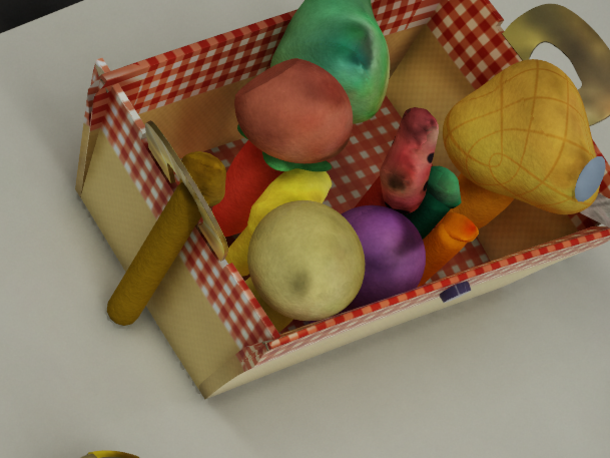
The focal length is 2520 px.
What distance separates the pinkish-red toy near 403,166 from the camera?
(A) 4 feet (B) 7 feet
-> A
Can you tell how far the spot at 207,372 is from the camera?
(A) 4 feet (B) 9 feet (C) 2 feet
-> A
I want to know how far the spot at 144,358 is from the camera.
(A) 4 feet (B) 7 feet
-> A
Is the spot at 407,429 out past 6 feet from the camera?
(A) No (B) Yes
-> A
Camera distance of the pale yellow round toy near 294,280?
(A) 4 feet (B) 8 feet (C) 2 feet (D) 1 foot
-> A
